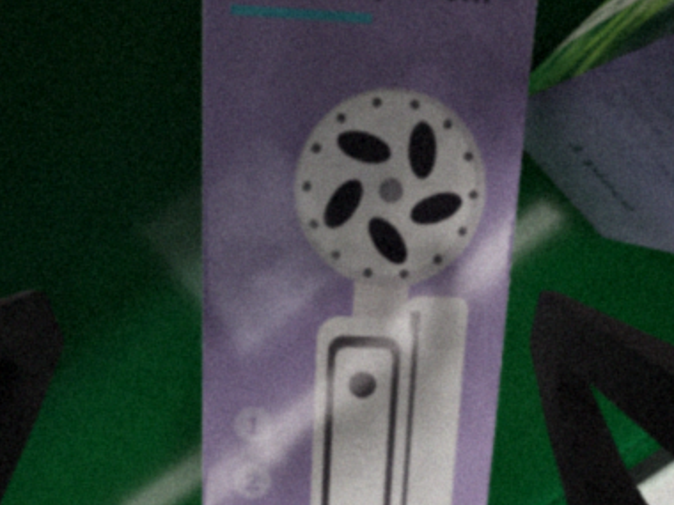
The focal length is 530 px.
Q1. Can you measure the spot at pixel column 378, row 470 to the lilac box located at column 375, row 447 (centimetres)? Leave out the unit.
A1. 0.7

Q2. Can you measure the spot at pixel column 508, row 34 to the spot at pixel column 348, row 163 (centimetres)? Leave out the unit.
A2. 4.9

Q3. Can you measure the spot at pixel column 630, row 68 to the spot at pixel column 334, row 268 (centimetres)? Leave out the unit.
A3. 7.8

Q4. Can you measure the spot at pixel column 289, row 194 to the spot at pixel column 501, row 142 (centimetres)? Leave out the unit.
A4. 5.4

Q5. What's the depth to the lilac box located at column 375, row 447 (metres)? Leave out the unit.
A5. 0.141

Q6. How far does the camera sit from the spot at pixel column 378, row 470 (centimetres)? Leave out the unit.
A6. 14.2

